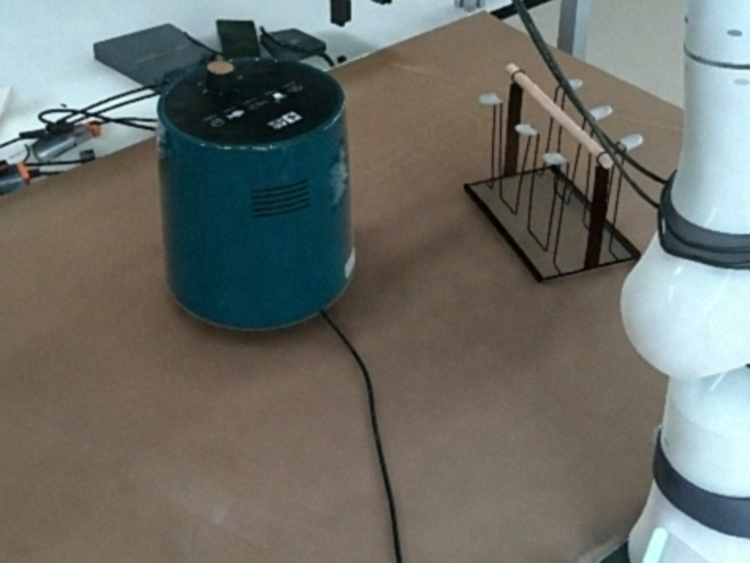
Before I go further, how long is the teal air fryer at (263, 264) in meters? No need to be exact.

0.3

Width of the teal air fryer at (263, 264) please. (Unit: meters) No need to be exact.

0.2

